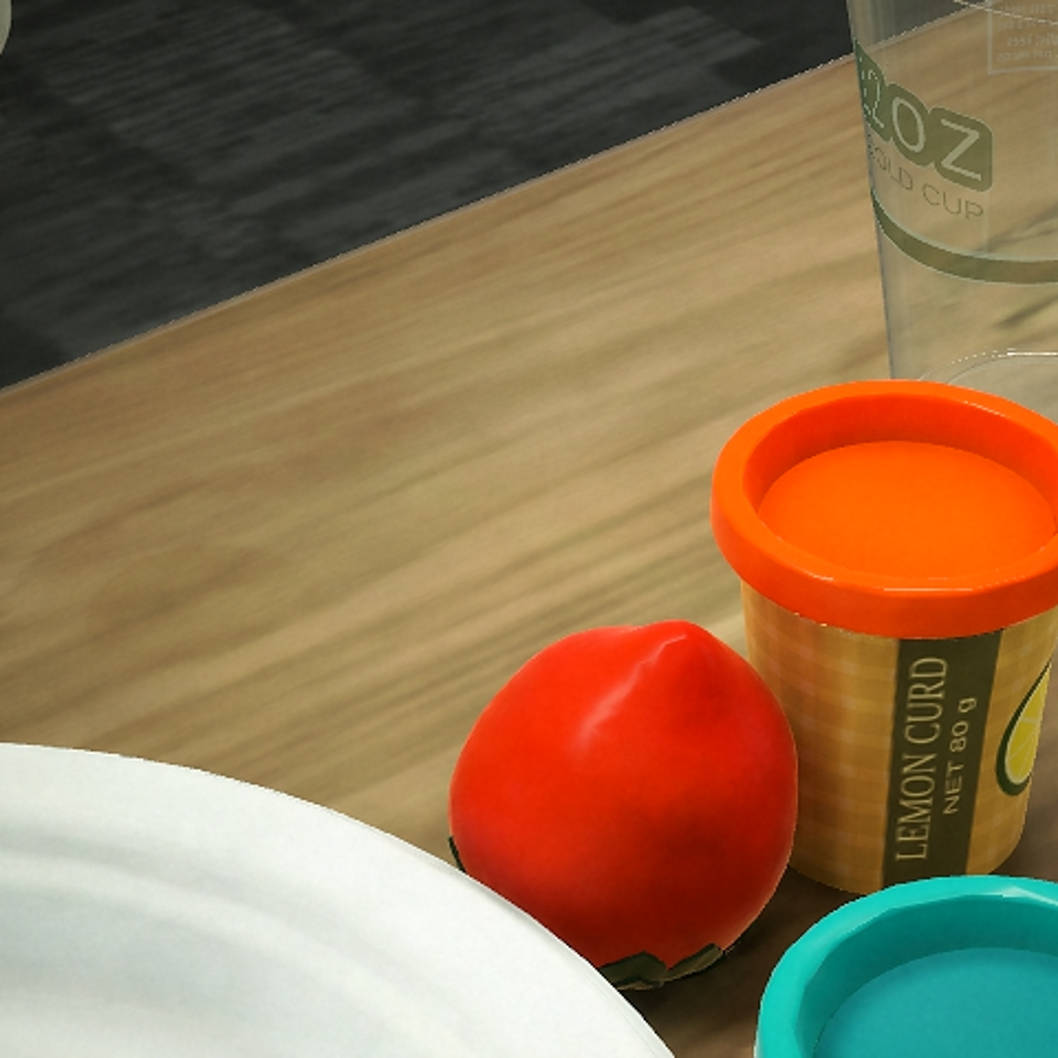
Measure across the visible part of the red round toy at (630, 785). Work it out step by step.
Actual size ≈ 4.4 cm
Endpoints: (501, 687), (773, 894)
Size in the image = √((773 − 501)² + (894 − 687)²) = 342 px
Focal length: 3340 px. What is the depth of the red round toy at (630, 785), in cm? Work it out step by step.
Distance from the camera = focal length × actual size ÷ size in the image = 3340 × 4.4 ÷ 342 = 43.0 cm
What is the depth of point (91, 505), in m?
0.524
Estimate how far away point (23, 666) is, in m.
0.489
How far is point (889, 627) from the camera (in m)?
0.416
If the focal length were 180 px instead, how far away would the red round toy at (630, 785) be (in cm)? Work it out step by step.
Distance from the camera = focal length × actual size ÷ size in the image = 180 × 4.4 ÷ 342 = 2.3 cm
